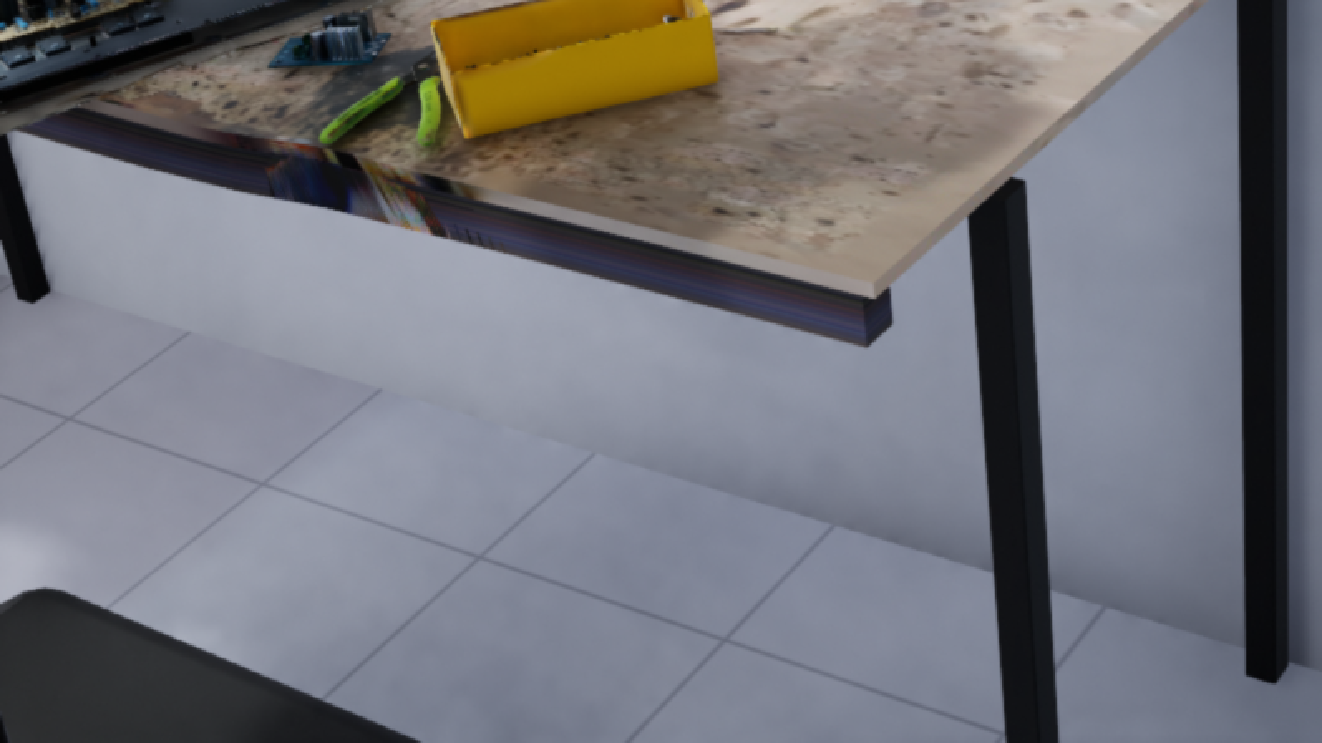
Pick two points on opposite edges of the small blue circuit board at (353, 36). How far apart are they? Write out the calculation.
True span ≈ 8.0 cm
Edge pixels: (285, 44), (391, 33)
Span in pixels = √((391 − 285)² + (44 − 33)²) = 107 px
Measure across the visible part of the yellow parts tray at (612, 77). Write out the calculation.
True span ≈ 18.7 cm
Edge pixels: (443, 81), (711, 21)
Span in pixels = √((711 − 443)² + (81 − 21)²) = 275 px
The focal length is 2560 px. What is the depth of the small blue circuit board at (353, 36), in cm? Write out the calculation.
Distance = focal length × true span / span in pixels = 2560 × 8.0 / 107 = 191.4 cm
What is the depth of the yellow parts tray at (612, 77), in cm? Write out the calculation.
Distance = focal length × true span / span in pixels = 2560 × 18.7 / 275 = 174.1 cm
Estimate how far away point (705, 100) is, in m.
1.756
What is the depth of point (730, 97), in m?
1.756
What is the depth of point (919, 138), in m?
1.676
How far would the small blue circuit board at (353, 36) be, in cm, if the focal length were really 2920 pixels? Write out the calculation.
Distance = focal length × true span / span in pixels = 2920 × 8.0 / 107 = 218.3 cm
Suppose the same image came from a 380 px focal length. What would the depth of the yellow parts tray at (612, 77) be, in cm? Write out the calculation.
Distance = focal length × true span / span in pixels = 380 × 18.7 / 275 = 25.8 cm
